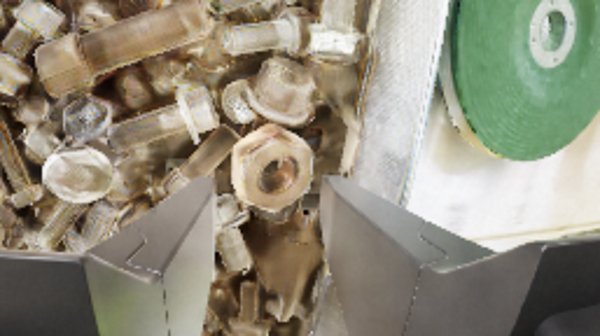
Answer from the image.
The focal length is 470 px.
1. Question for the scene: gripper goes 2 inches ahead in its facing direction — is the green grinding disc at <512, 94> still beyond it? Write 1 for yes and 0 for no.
0
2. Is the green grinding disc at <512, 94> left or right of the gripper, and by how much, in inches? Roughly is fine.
right: 3 inches
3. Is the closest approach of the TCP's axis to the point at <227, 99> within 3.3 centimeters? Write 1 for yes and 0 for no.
1
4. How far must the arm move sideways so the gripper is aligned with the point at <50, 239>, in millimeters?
left: 60 millimeters
